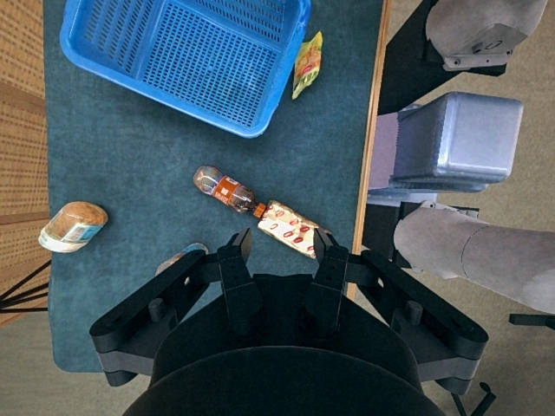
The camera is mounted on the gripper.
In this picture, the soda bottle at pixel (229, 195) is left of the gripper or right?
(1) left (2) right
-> (1)
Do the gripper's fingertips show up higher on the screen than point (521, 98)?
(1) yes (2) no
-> (2)
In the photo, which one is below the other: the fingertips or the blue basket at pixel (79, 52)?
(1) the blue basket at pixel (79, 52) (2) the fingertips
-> (2)
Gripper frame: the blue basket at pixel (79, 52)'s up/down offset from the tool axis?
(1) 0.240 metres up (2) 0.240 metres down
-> (1)
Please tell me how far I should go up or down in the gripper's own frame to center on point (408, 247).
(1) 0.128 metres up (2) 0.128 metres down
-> (2)
